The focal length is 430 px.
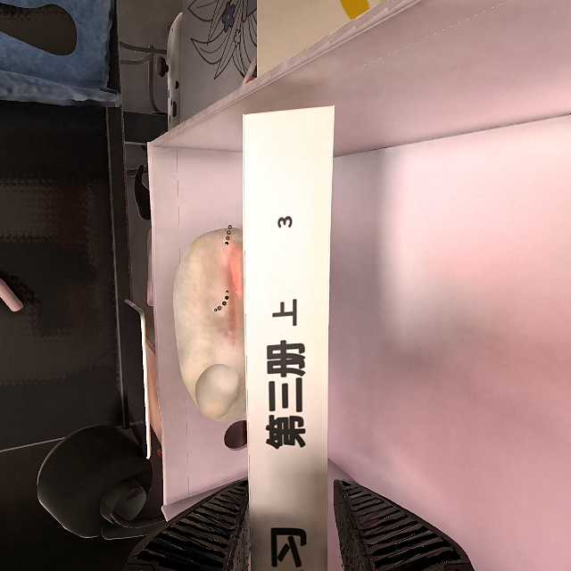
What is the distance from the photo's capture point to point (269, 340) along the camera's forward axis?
11.4 cm

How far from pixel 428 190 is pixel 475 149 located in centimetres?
2.8

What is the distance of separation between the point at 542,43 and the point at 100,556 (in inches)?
14.61

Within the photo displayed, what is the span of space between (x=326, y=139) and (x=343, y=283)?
0.155 metres

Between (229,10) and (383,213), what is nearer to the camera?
(383,213)

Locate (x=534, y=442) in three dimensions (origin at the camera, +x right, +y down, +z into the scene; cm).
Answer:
(9.3, 5.9, 16.1)

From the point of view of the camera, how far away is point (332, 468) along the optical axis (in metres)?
0.272

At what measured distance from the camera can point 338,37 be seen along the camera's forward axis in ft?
0.261

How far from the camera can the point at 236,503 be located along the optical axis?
0.437 ft

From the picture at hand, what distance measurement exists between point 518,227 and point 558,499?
99 mm

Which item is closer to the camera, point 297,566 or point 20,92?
point 297,566

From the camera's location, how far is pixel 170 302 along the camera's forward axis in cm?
22.4

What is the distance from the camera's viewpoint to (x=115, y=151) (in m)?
0.366

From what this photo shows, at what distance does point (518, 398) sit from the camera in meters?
0.165

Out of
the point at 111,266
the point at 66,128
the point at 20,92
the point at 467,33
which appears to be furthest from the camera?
the point at 111,266

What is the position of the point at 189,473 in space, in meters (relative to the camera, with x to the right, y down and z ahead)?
(-0.054, 0.106, 0.245)

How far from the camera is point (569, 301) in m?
0.147
